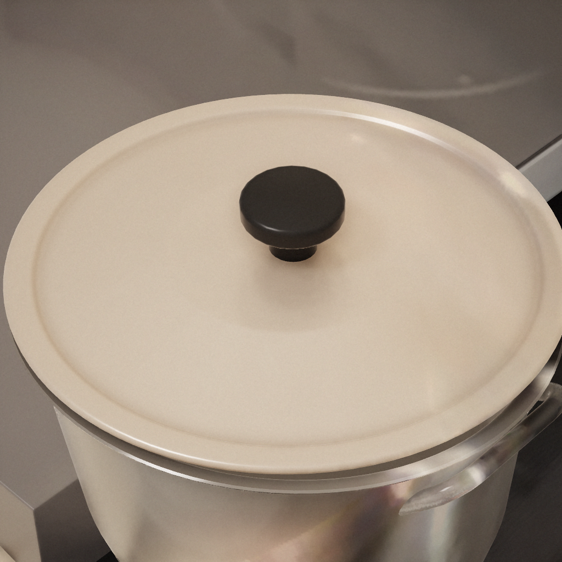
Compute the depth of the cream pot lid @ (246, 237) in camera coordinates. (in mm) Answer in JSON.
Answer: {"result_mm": 590}
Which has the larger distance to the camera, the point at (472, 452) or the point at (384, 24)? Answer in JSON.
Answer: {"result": "point at (384, 24)"}
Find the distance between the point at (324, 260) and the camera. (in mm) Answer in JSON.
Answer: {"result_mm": 581}
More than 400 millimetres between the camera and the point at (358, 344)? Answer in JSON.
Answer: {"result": true}
